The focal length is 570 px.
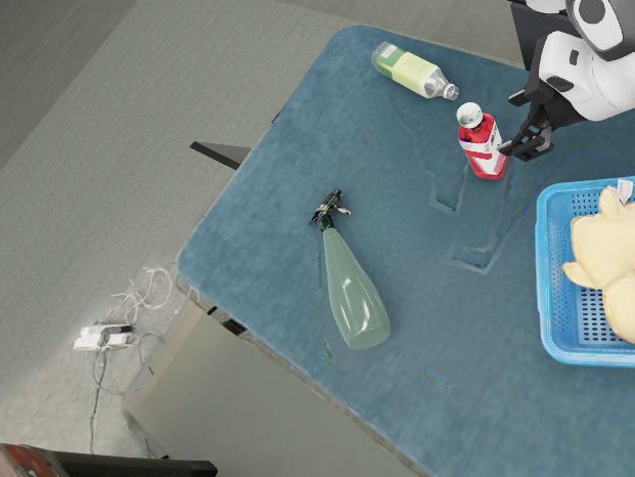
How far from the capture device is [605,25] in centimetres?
56.4

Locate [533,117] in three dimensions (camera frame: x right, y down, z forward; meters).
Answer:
(0.305, -0.169, 0.749)

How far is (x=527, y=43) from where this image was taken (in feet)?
3.879

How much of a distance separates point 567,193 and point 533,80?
22.0 centimetres

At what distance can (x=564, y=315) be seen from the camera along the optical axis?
79.9cm

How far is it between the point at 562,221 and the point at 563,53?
12.15 inches

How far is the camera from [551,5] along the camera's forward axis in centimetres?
103.1

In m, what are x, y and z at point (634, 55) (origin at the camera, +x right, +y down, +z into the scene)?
(0.351, -0.200, 0.572)

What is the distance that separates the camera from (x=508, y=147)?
0.798 m

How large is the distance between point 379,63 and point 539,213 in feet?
1.639

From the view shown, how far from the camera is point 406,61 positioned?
109.8cm

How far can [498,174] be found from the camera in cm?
95.8

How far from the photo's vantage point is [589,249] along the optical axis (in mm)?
769

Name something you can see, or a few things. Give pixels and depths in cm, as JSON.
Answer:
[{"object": "green spray bottle", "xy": [348, 306], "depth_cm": 92.9}, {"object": "clear bottle", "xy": [416, 67], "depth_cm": 108.0}, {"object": "yellow duck plush", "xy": [623, 268], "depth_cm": 75.4}, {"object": "red white juice bottle", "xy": [474, 149], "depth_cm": 89.5}]

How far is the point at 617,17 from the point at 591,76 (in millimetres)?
91
